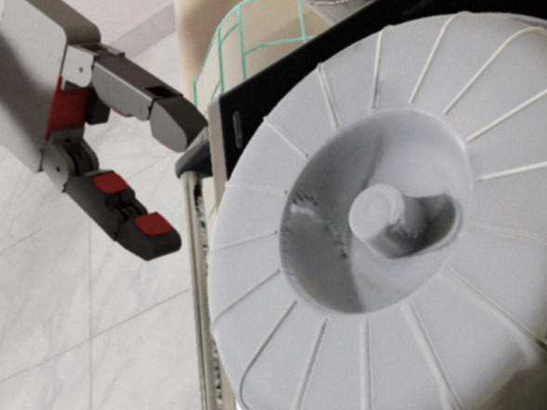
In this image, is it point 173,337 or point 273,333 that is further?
point 173,337

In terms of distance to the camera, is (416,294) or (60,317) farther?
(60,317)

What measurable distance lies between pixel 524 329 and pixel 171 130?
51.2cm

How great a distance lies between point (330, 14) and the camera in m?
0.874

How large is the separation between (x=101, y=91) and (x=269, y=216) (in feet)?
1.404

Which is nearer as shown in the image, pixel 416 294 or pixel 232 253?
pixel 416 294

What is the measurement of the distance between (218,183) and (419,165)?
0.196m

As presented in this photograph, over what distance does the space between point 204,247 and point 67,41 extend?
1.146 ft

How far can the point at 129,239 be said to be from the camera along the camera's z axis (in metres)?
0.944

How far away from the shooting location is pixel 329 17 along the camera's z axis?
884 mm

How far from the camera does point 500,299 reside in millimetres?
434

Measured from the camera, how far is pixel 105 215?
0.959m

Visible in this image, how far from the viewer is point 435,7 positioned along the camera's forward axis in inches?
24.19

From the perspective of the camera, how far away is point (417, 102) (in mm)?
511

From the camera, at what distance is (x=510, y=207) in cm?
44.8

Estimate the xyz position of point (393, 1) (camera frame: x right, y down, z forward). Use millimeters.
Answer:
(85, -144, 643)

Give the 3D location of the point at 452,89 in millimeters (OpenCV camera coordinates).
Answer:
(99, -64, 501)
